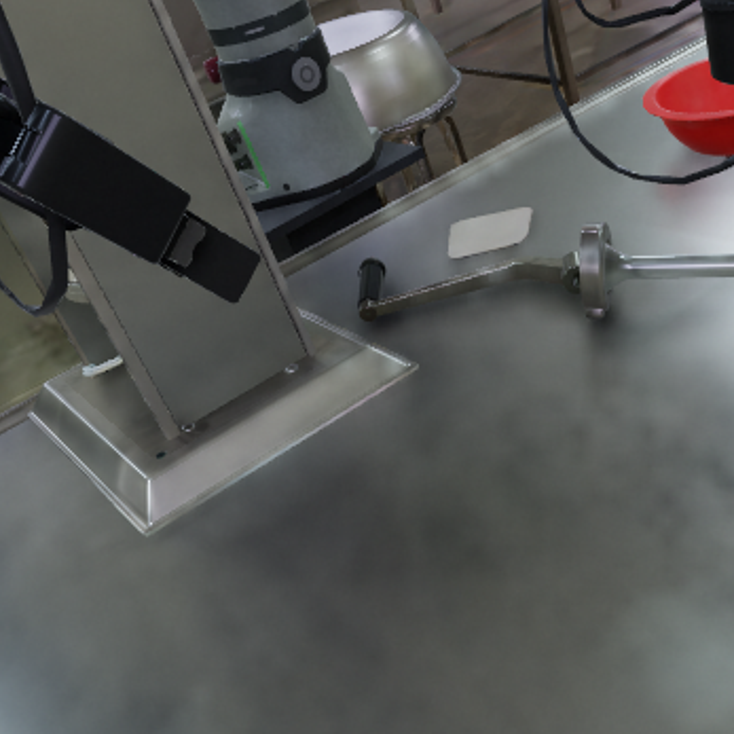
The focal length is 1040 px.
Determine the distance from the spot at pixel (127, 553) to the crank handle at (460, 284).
roughly 35.0 cm
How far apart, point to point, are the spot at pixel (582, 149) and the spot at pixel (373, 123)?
roughly 157.4 cm
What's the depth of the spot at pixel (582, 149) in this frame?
roughly 112.0 cm
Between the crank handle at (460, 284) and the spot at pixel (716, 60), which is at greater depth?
the crank handle at (460, 284)
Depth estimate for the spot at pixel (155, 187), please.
roughly 37.5 cm
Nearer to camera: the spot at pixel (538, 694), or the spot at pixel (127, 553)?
the spot at pixel (538, 694)
